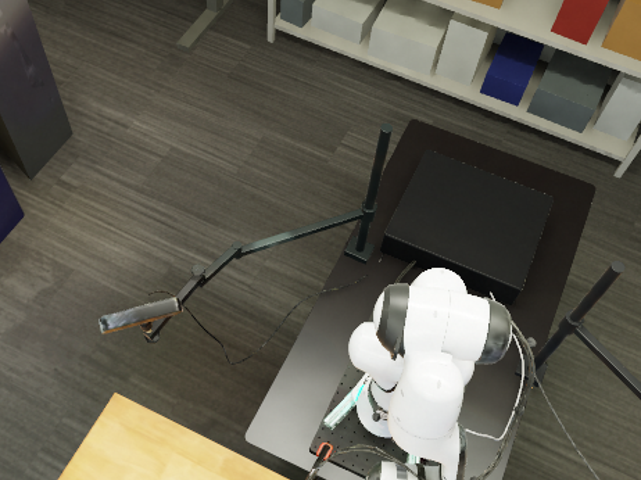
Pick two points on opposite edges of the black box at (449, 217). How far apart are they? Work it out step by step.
Actual span: about 40.0 cm
Endpoints: (401, 198), (535, 252)
Apparent span = sqrt((535 - 401)^2 + (252 - 198)^2) = 144 px
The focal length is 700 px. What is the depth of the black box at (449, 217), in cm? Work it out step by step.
Depth = focal length * actual span / apparent span = 700 * 40.0 / 144 = 194.4 cm
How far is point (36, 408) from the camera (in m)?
2.564
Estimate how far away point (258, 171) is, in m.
3.159
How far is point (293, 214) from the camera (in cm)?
304.7
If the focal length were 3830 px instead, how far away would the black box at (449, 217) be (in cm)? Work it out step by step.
Depth = focal length * actual span / apparent span = 3830 * 40.0 / 144 = 1063.9 cm
